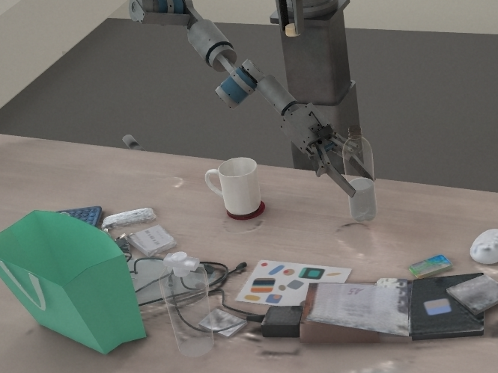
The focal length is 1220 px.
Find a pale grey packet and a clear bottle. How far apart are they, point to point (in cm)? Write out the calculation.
Pale grey packet: at (107, 223), depth ≈ 275.7 cm
Clear bottle: at (353, 158), depth ≈ 250.7 cm
Difference in the image plane ≈ 56.8 cm
Depth difference = 275.7 - 250.7 = 25.0 cm
Total distance = √(difference in the image plane² + depth difference²) = √(56.8² + 25.0²) = 62.1 cm
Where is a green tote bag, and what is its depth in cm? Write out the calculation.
Position in the image: (79, 291)
Edge pixels: (23, 217), (125, 341)
Apparent size = √((125 - 23)² + (341 - 217)²) = 161 px
Real size ≈ 31.1 cm
Distance from the camera = focal length × real size / apparent size = 1220 × 31.1 / 161 = 235.7 cm
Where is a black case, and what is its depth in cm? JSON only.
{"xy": [429, 303], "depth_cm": 235.5}
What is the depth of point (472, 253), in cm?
248.1
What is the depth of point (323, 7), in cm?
276.9
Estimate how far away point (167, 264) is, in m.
2.244
